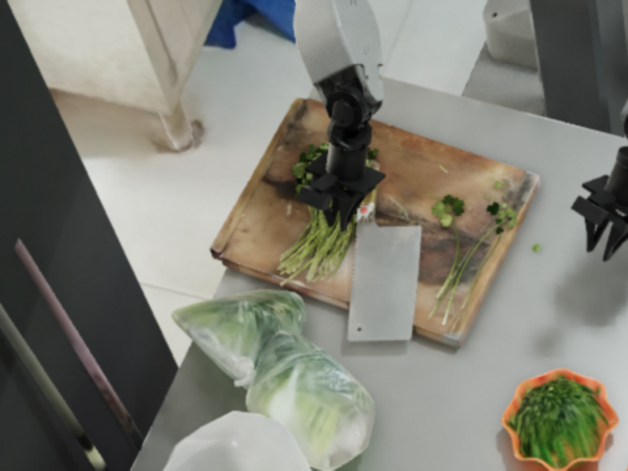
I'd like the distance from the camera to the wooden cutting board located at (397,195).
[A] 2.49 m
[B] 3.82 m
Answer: B
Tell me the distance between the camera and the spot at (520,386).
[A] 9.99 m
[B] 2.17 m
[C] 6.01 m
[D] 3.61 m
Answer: D
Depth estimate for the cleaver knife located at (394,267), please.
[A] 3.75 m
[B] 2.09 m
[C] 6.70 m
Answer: A
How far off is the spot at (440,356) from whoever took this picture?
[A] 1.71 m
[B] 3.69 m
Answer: B
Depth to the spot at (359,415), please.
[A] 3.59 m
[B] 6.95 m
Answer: A
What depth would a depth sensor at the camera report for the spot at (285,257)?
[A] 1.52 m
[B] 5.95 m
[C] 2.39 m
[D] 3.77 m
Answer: D
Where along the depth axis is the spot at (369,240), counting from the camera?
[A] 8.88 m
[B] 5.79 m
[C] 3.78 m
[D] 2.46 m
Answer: C
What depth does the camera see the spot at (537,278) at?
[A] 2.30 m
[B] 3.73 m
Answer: B
